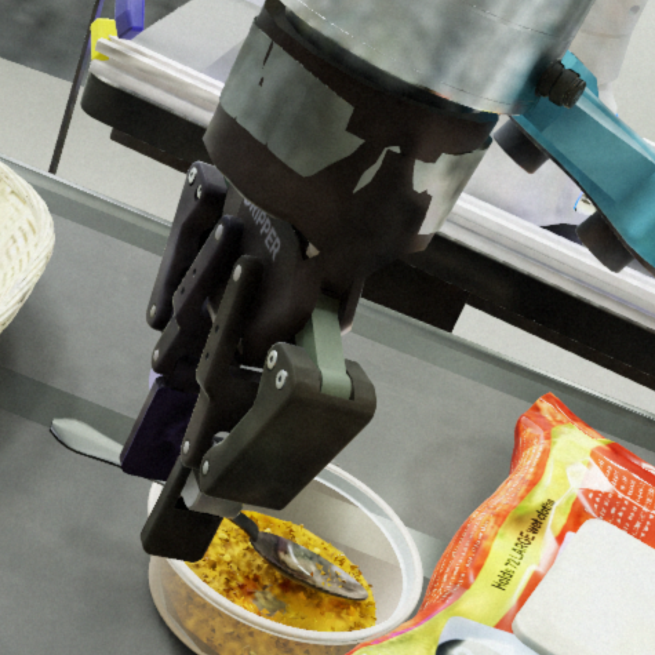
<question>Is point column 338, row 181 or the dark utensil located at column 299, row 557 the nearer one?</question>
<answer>Of the two, point column 338, row 181 and the dark utensil located at column 299, row 557, the one nearest the camera is point column 338, row 181.</answer>
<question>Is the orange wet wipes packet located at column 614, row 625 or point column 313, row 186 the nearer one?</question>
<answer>Of the two, the orange wet wipes packet located at column 614, row 625 and point column 313, row 186, the one nearest the camera is point column 313, row 186.</answer>
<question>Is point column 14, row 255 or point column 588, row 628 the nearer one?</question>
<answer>Of the two, point column 14, row 255 and point column 588, row 628, the one nearest the camera is point column 588, row 628.</answer>
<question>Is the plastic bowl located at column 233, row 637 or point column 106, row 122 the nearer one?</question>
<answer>Of the two, the plastic bowl located at column 233, row 637 and point column 106, row 122, the one nearest the camera is the plastic bowl located at column 233, row 637.</answer>
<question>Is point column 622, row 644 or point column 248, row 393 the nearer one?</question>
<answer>Of the two, point column 622, row 644 and point column 248, row 393, the one nearest the camera is point column 248, row 393.</answer>
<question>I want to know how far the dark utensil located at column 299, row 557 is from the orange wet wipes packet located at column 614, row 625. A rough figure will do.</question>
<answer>A string stretched from the dark utensil located at column 299, row 557 to the orange wet wipes packet located at column 614, row 625 would measure 13 centimetres.</answer>
